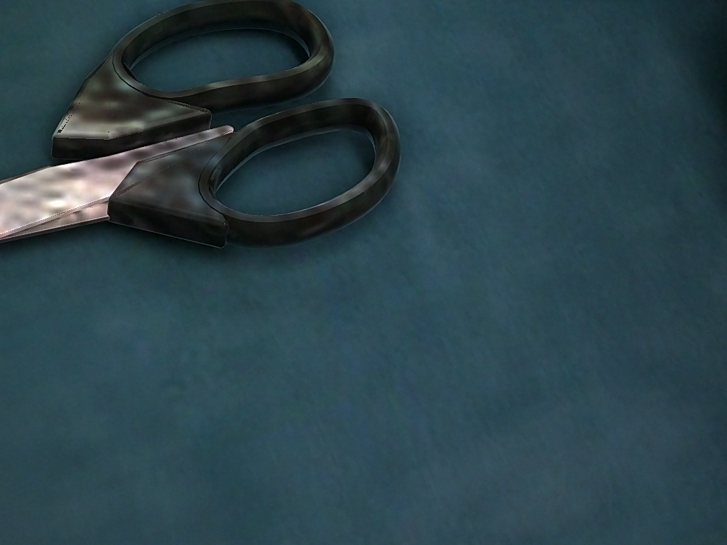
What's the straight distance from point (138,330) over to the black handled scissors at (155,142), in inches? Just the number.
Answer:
1.7
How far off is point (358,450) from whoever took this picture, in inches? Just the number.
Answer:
19.1
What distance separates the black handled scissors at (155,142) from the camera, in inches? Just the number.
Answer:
20.1
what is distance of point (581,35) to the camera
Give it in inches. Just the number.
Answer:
21.7
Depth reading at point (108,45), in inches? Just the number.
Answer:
20.9
